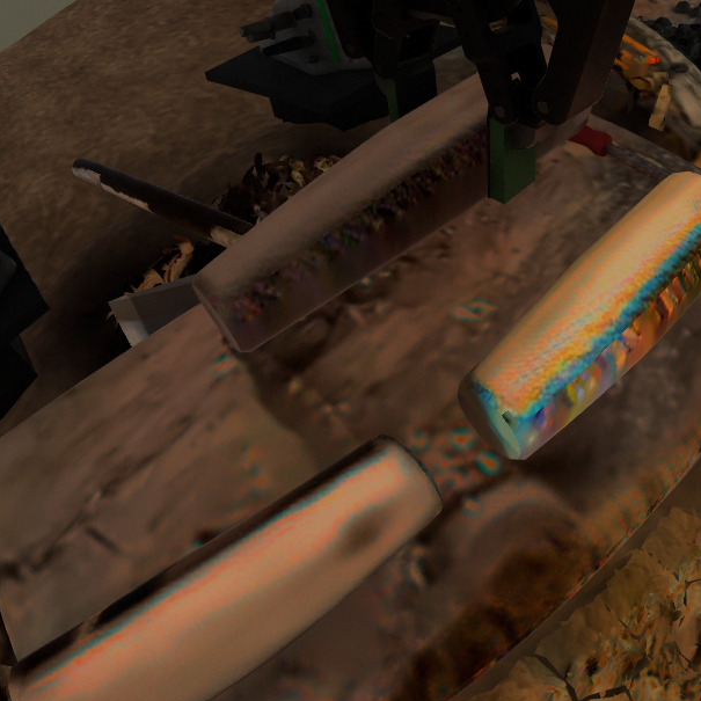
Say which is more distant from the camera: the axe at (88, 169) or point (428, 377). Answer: the axe at (88, 169)
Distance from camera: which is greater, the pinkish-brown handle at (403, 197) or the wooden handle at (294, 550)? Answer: the pinkish-brown handle
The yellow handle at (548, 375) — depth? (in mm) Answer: about 170 mm
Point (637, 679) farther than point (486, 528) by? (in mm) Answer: about 50 mm
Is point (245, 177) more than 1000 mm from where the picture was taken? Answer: nope
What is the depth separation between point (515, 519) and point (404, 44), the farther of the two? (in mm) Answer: about 30 mm
